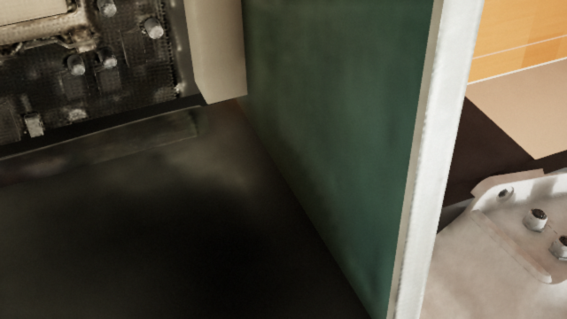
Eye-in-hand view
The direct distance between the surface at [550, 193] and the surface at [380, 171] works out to 381 millimeters.
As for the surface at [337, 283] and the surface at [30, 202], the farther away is the surface at [30, 202].
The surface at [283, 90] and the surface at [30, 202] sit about 118 millimeters from each other.
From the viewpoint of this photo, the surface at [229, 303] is 225 millimeters away.
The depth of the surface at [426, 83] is 130 millimeters.
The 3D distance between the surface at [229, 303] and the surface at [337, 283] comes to 40 millimeters.
